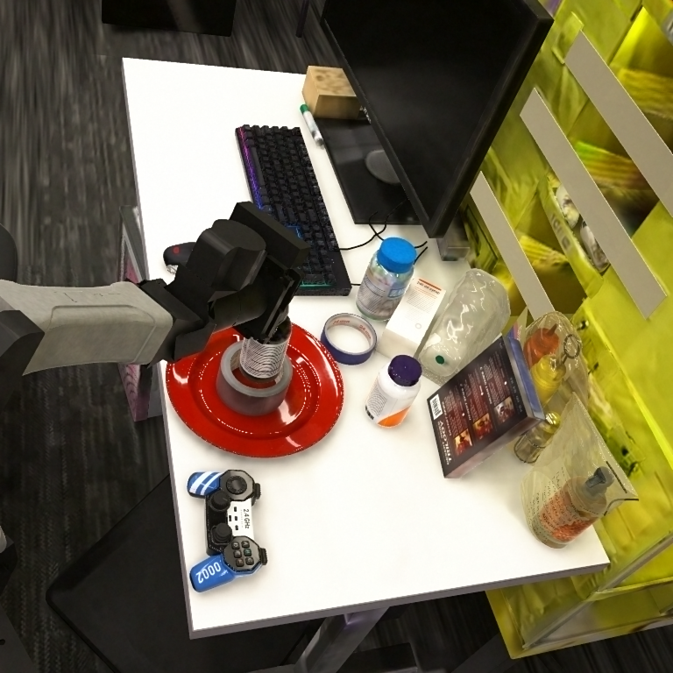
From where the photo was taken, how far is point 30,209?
222.7cm

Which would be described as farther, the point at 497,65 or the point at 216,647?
the point at 216,647

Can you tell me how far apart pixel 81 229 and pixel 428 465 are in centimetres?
153.1

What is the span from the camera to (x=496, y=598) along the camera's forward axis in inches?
55.22

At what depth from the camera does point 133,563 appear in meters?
1.63

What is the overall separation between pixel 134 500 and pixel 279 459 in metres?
0.82

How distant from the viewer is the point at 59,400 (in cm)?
184.5

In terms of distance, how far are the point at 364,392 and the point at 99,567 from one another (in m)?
0.82

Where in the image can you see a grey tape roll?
(244, 396)

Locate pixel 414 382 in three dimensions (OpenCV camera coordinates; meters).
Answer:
(0.110, 0.064, 1.050)

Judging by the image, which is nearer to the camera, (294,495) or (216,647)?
(294,495)

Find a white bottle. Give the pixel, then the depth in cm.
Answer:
(385, 393), 106.3 cm

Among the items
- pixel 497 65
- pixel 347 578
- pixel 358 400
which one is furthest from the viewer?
pixel 358 400

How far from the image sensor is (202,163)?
1403 millimetres

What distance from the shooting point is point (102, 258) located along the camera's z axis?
217.5 cm

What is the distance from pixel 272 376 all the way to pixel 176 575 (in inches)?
31.75

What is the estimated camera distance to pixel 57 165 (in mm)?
2379

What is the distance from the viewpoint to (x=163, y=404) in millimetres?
1057

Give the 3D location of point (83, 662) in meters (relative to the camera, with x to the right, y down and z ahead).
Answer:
(-0.501, 0.645, 1.486)

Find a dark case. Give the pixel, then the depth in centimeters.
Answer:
(485, 424), 104.1 centimeters
